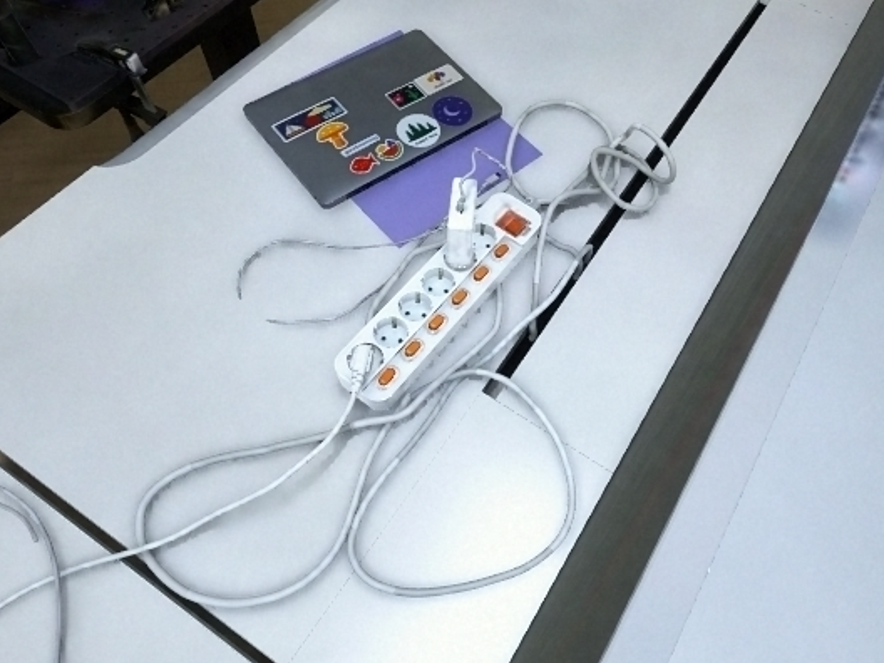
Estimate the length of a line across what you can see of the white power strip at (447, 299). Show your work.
Actual span ≈ 7.9 cm
Endpoints: (418, 272), (468, 319)
Apparent span = √((468 - 418)² + (319 - 272)²) = 69 px
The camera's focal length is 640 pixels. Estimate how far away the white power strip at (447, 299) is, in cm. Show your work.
Distance = focal length × actual span / apparent span = 640 × 7.9 / 69 = 73.3 cm
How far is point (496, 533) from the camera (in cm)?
66.0
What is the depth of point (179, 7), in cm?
92.8
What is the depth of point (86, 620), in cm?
59.2
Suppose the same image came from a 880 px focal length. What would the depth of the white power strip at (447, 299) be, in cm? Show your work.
Distance = focal length × actual span / apparent span = 880 × 7.9 / 69 = 100.8 cm
